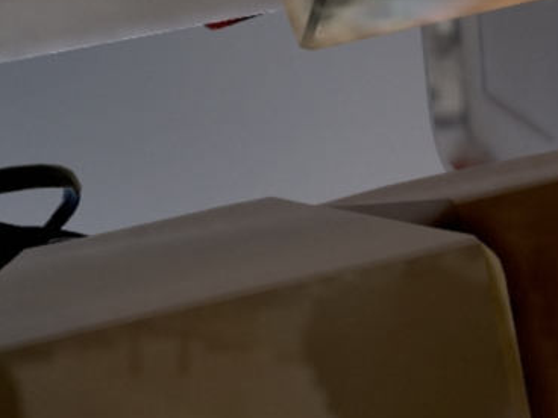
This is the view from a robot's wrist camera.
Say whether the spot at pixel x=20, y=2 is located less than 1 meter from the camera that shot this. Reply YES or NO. YES
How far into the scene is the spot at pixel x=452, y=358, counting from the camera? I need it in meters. 0.108 meters
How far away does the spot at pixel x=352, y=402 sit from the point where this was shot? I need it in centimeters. 10.6 centimeters
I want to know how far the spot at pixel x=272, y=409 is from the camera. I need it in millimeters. 105 millimeters
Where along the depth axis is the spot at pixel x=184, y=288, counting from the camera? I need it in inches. 4.7 inches
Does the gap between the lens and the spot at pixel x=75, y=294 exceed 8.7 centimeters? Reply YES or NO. YES
